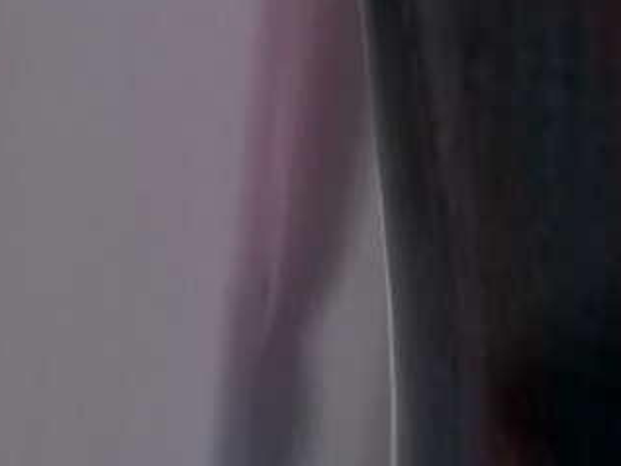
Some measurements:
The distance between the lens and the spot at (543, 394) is 0.124 metres.
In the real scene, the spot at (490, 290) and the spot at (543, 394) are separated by 0.010 metres, point to point.
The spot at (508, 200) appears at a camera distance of 0.122 metres.
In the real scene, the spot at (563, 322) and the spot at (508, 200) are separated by 0.011 metres, point to point.
